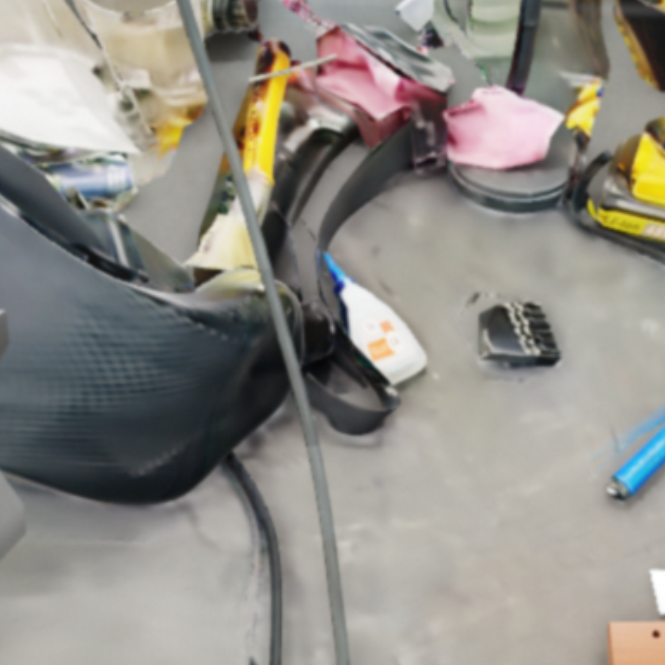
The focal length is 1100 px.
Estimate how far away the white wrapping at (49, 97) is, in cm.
72.5
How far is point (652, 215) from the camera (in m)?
0.681
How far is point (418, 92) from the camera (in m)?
0.701
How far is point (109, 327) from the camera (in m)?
0.517
